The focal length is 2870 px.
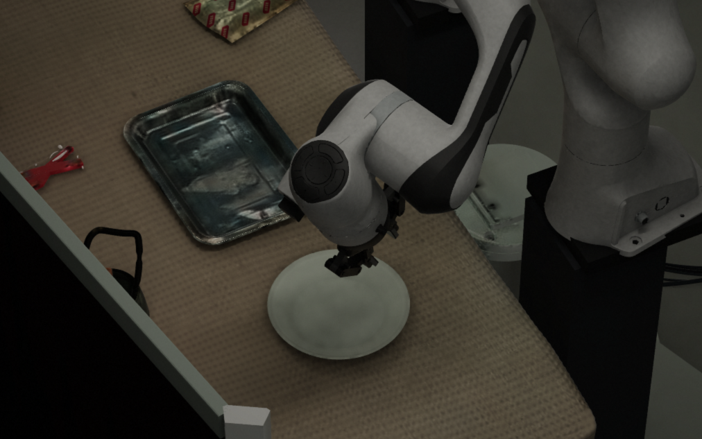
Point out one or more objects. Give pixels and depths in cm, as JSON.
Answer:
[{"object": "metal tray", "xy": [220, 179], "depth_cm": 383.8}]

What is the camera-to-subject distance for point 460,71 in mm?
4158

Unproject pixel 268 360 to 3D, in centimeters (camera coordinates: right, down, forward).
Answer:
(-10.5, 17.9, 363.5)

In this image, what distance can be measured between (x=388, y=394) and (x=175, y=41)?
0.694m

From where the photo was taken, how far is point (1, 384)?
279.3 cm

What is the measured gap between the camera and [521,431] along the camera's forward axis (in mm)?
3559

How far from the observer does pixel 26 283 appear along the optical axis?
257.5cm

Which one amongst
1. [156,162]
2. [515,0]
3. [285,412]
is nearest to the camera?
[515,0]

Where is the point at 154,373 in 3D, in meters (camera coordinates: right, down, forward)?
(-0.164, 0.129, 2.395)

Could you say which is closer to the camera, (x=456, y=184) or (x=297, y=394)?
(x=456, y=184)

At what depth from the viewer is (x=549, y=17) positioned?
11.663 ft

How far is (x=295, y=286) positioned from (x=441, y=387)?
9.64 inches

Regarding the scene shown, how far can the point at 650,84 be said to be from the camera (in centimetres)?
344.3

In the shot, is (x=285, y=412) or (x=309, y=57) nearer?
(x=285, y=412)

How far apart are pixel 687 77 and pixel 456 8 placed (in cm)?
62.9

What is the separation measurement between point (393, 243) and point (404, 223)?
3.7 centimetres

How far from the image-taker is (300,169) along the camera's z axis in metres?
3.200

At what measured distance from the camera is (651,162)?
12.103ft
